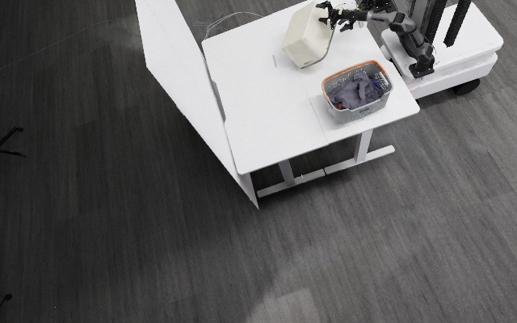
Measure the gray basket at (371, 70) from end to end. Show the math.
Real size ≈ 39.3 cm
Opposite edges: (326, 105), (389, 77)
Apparent size = √((389 - 326)² + (105 - 77)²) = 69 px
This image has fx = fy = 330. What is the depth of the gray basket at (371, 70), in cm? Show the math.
Depth = focal length × real size / apparent size = 330 × 39.3 / 69 = 188.0 cm
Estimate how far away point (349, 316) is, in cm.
231.6
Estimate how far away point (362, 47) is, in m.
2.268
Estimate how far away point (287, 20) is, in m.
2.494
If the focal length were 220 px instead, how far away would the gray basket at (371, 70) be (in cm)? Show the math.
Depth = focal length × real size / apparent size = 220 × 39.3 / 69 = 125.3 cm
